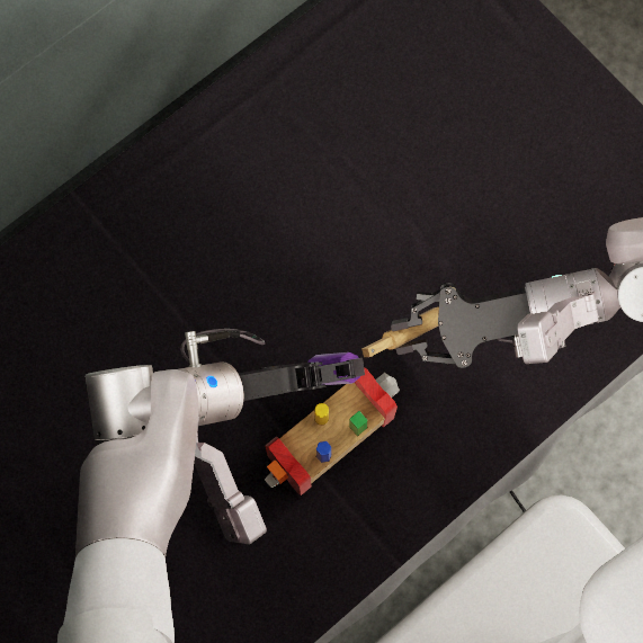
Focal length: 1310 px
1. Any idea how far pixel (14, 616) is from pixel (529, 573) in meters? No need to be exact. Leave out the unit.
0.8
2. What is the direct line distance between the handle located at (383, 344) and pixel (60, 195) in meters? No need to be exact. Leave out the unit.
1.1
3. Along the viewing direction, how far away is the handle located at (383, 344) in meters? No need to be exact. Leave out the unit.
1.4
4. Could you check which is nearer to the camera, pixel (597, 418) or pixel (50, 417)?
pixel (50, 417)
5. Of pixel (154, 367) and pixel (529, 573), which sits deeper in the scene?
pixel (529, 573)
